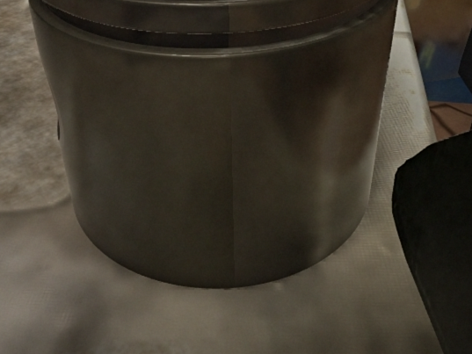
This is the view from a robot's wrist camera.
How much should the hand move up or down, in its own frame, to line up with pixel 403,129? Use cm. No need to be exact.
down 6 centimeters

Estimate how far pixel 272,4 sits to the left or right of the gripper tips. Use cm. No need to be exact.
right 2 centimeters

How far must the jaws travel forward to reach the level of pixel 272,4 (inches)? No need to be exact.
1 inch

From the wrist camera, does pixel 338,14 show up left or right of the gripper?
right

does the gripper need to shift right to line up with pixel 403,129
yes

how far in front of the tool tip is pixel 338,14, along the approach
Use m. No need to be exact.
0.04 meters

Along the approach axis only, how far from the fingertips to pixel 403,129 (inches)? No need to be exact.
4 inches

